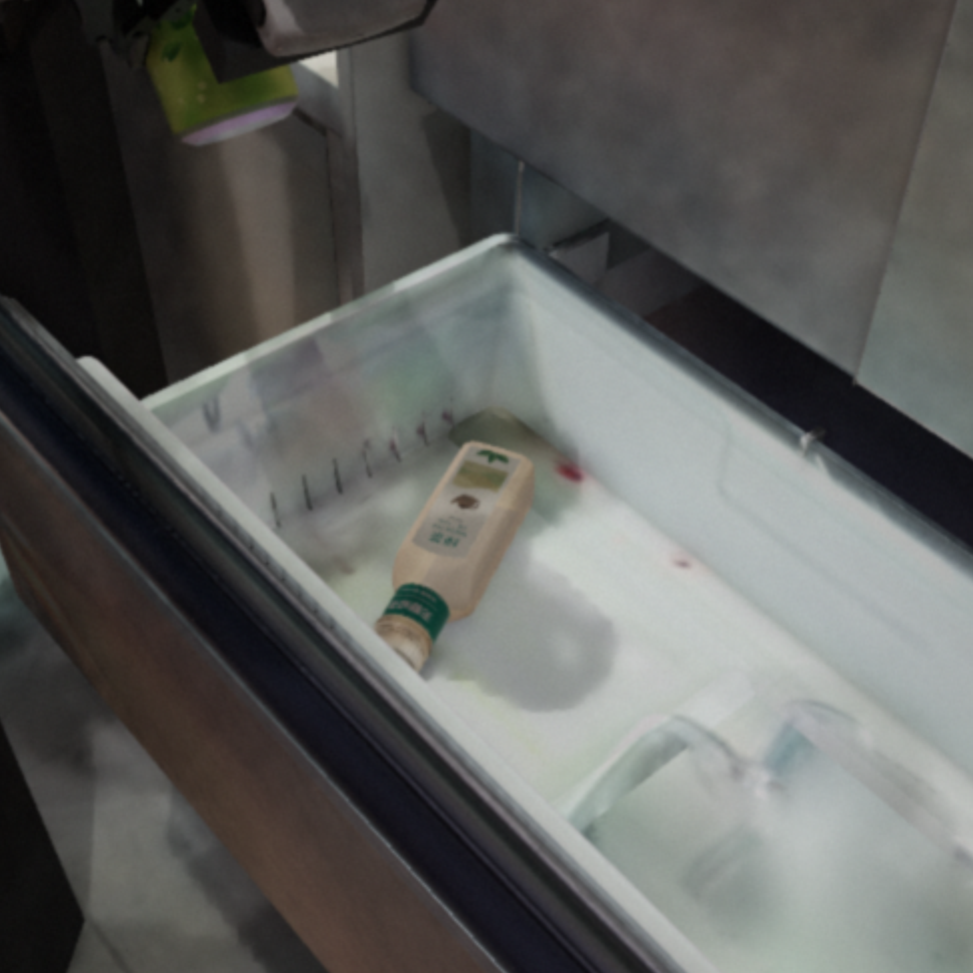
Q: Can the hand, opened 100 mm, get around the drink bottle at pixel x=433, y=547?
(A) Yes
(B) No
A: (A) Yes
